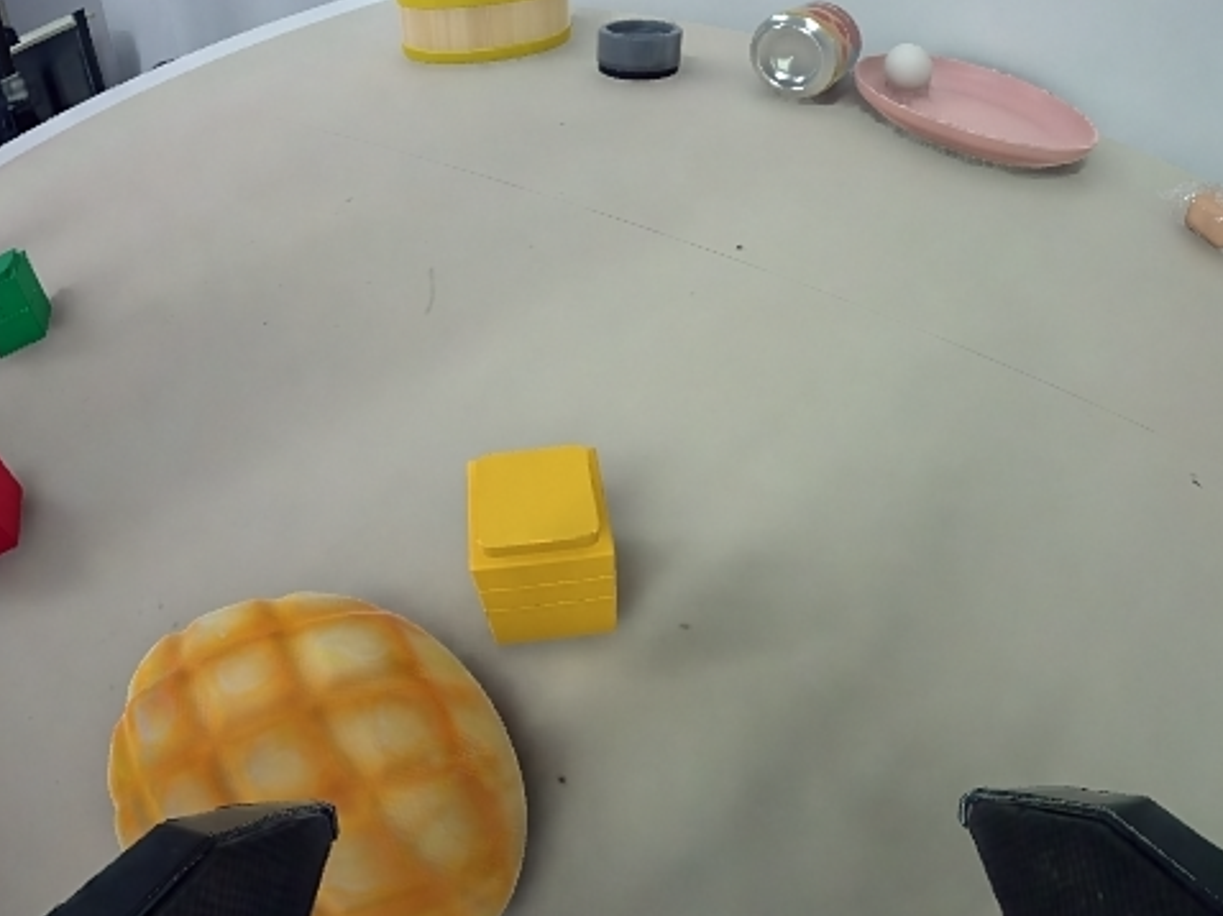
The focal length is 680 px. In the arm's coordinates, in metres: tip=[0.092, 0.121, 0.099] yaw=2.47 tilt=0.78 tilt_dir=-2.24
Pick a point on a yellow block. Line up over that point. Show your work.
Yellow block: at (543, 513)
Going straight down, the gripper lands at: (644, 881)
Gap right in the image ~ -0.021 m
Gap up in the image ~ 0.074 m
Image right, in the arm's axes = (cos(yaw), sin(yaw)) = (cos(2.47), sin(2.47)) = (-0.783, 0.622)
Image up, in the arm's axes = (-sin(yaw), cos(yaw)) = (-0.622, -0.783)
Move = gap right * image right + gap up * image up = -0.021 * (-0.783, 0.622) + 0.074 * (-0.622, -0.783) = (-0.030, -0.071) m
Target = tip + move = (0.092, 0.121) + (-0.030, -0.071) = (0.062, 0.050) m
Distance to move = sqrt((-0.030)**2 + (-0.071)**2) = 0.077 m
Already lined up (within 0.02 m)? 0.077 >= 0.02, so no
